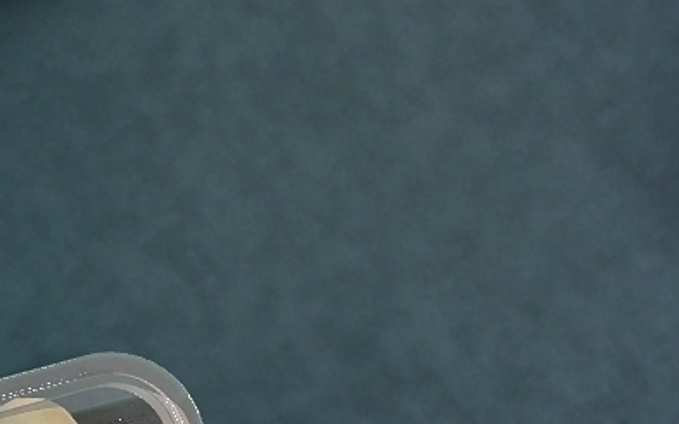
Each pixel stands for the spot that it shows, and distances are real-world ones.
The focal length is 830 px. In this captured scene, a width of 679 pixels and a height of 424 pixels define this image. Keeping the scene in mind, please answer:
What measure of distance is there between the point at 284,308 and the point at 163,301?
0.04 m

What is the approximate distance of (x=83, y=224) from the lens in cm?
26.3

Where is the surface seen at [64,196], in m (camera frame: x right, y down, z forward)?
(-0.087, -0.005, 0.264)

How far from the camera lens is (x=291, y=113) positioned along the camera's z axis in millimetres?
264

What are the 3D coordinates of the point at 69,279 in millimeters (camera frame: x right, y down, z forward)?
(-85, 21, 262)

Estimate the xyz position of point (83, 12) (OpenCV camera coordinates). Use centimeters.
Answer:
(-8.1, -6.2, 26.9)

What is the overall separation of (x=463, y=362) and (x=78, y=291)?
123mm

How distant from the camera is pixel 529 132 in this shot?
261 millimetres

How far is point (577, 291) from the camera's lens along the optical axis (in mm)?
257

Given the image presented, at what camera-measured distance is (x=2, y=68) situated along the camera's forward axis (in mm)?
268

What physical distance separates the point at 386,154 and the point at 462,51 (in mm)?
40

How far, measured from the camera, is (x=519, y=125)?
0.26m

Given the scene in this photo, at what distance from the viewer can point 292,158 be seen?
263mm

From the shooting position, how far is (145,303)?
0.26 metres

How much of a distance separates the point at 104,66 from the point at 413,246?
11.3 centimetres

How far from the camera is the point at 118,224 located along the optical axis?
26.3cm

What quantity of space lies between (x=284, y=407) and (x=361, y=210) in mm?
66
